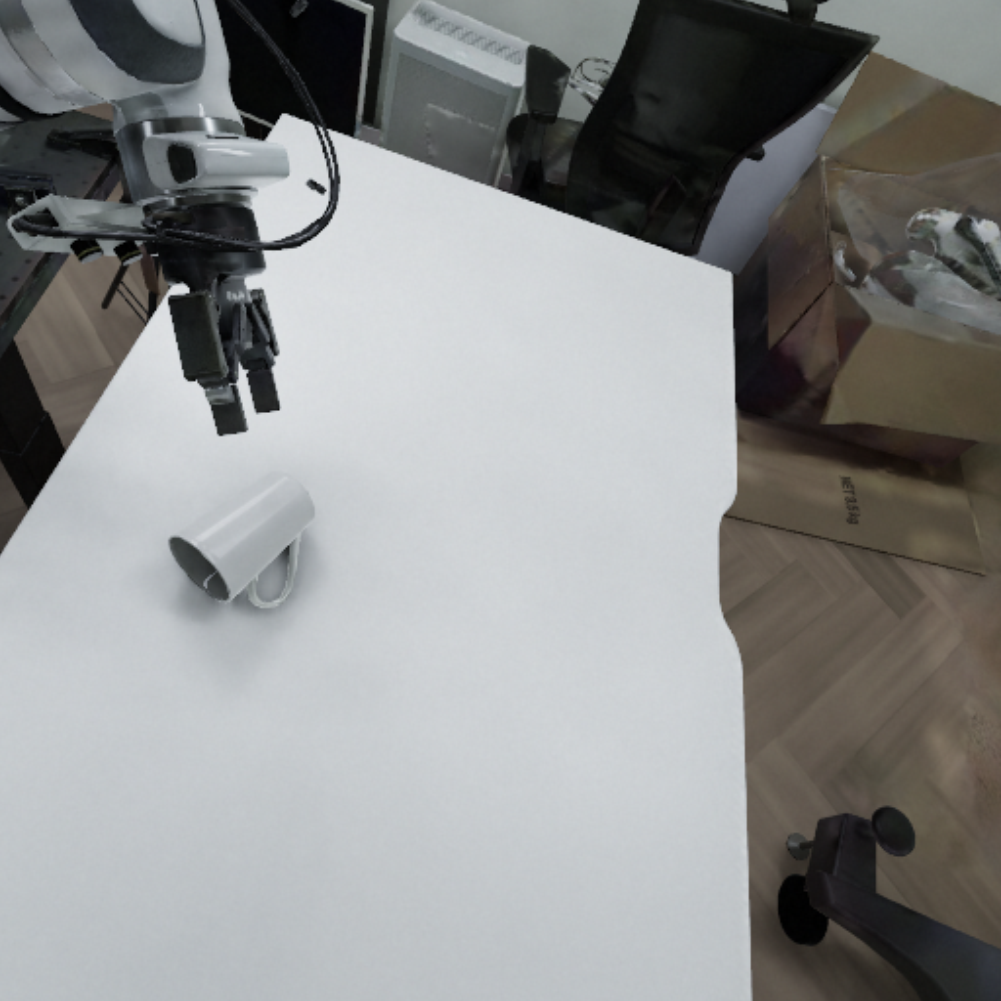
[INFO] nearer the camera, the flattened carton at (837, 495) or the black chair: The black chair
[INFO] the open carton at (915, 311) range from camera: 1.77 m
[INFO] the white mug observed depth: 0.69 m
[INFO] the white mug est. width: 0.14 m
